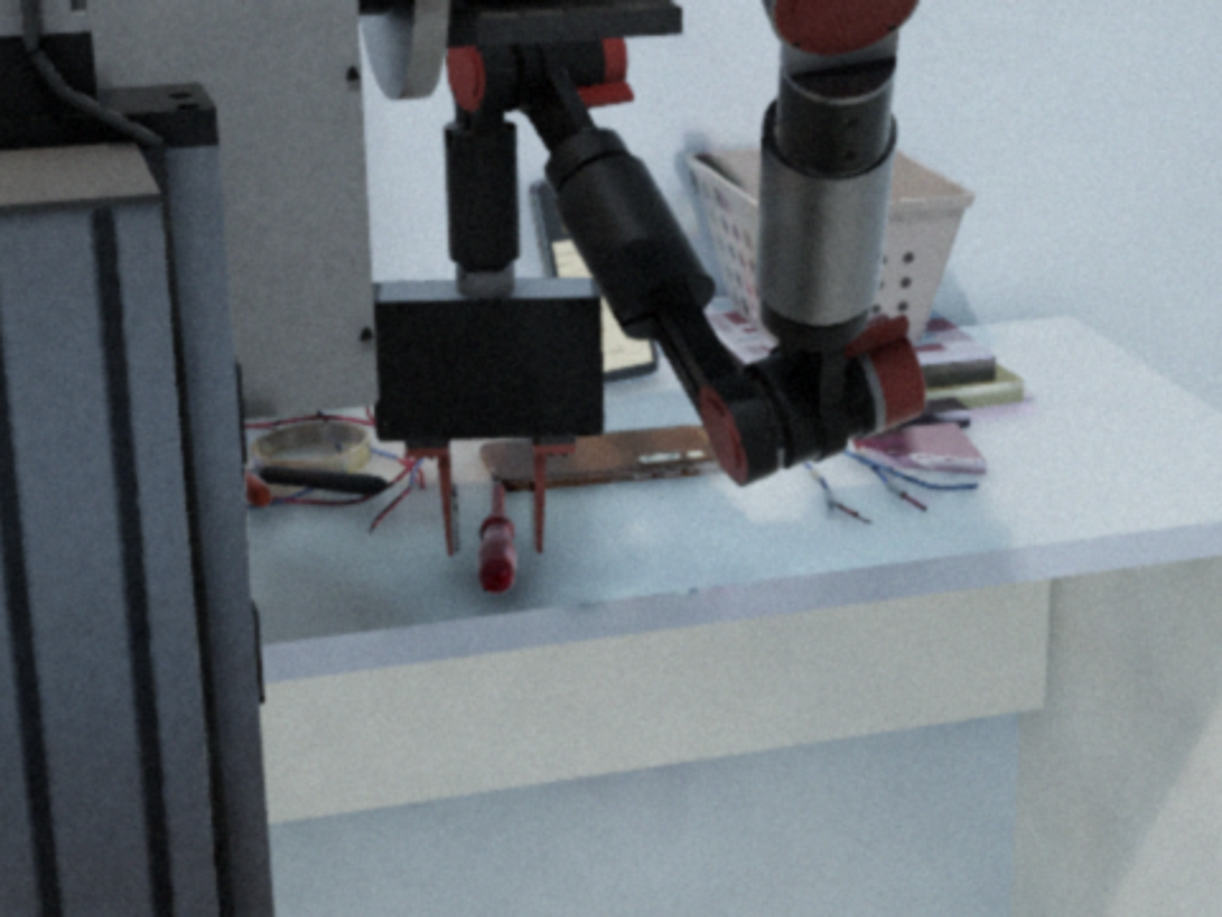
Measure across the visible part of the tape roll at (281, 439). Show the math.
True size ≈ 8.7 cm
Edges: (249, 448), (371, 448)
Apparent size = 371 - 249 = 122 px
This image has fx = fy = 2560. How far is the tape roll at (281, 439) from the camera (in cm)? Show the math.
Depth = focal length · true size / apparent size = 2560 · 8.7 / 122 = 182.6 cm
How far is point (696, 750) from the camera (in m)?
2.103
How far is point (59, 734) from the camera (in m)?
0.914
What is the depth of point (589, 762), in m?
2.074
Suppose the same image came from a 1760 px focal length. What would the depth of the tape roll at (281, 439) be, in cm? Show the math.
Depth = focal length · true size / apparent size = 1760 · 8.7 / 122 = 125.5 cm
